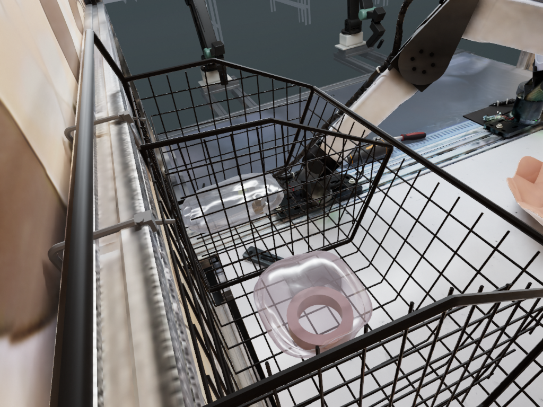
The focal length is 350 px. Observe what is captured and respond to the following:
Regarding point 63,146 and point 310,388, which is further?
point 310,388

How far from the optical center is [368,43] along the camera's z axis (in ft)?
4.35

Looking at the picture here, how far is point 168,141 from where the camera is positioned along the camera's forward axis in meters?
0.16

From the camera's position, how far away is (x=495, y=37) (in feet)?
1.41

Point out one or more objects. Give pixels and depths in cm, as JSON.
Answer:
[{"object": "black wire basket", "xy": [77, 299], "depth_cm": 5.1}]

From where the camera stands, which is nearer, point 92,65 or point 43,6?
point 92,65

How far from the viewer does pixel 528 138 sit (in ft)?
2.81

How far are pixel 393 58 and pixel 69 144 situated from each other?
469 millimetres

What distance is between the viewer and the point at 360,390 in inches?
4.25

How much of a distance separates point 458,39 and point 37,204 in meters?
0.48

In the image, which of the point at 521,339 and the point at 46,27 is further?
the point at 521,339

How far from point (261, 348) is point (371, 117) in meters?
0.40

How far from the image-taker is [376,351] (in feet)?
1.64

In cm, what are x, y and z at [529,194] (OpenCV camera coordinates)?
(49.6, -1.8, 67.2)

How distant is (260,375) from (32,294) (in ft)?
1.74

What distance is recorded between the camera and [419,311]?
0.08m

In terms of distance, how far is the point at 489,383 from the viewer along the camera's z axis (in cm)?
45.0

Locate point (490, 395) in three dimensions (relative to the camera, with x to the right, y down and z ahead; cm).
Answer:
(10.2, 9.0, 16.3)
